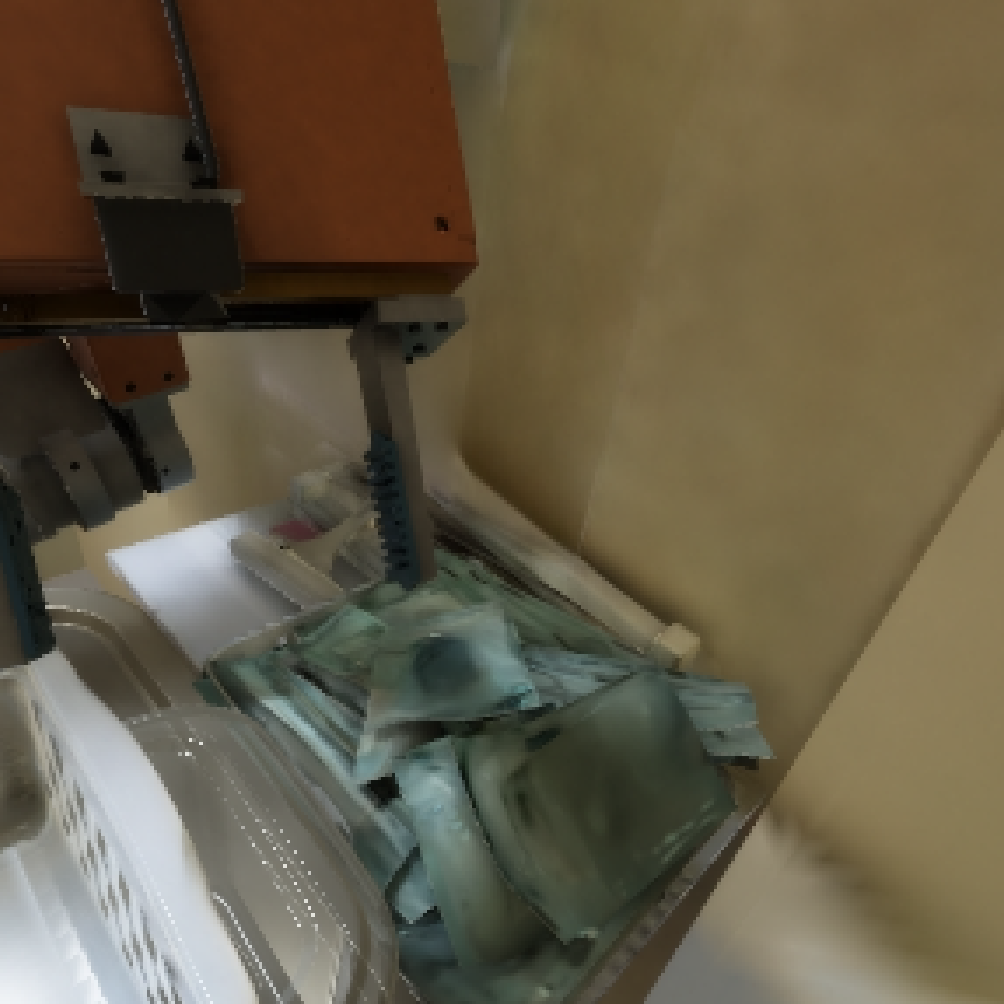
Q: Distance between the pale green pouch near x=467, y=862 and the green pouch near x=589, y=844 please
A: 6.2 cm.
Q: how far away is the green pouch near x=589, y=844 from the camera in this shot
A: 33.0 cm.
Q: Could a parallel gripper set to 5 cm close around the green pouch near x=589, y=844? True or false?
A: False.
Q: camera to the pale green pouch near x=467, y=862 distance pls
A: 32.2 cm.
